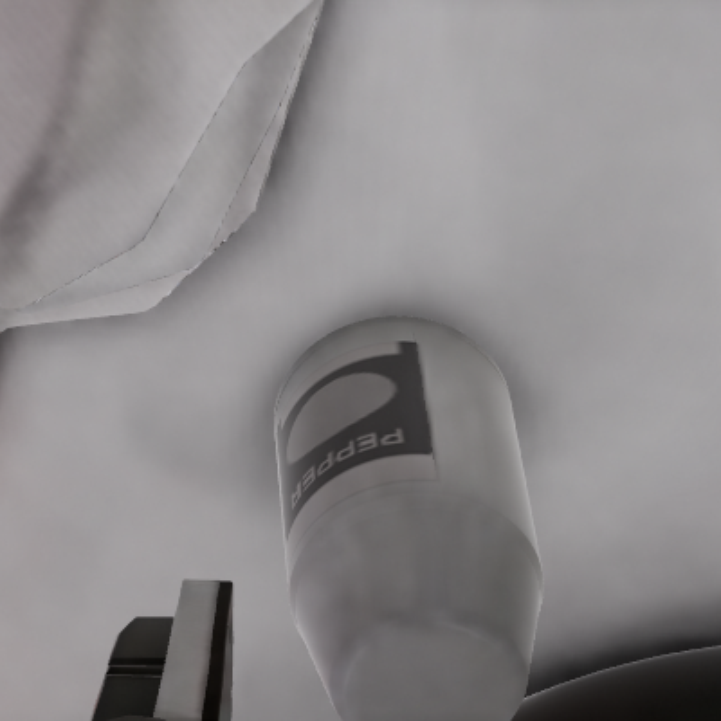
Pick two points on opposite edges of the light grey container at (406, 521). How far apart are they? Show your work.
True size ~ 3.9 cm
Endpoints: (283, 532), (531, 510)
Size in pixels = sqrt((531 - 283)**2 + (532 - 510)**2) = 249 px
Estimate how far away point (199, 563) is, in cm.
25.4
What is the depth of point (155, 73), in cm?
19.2
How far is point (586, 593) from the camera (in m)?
0.256
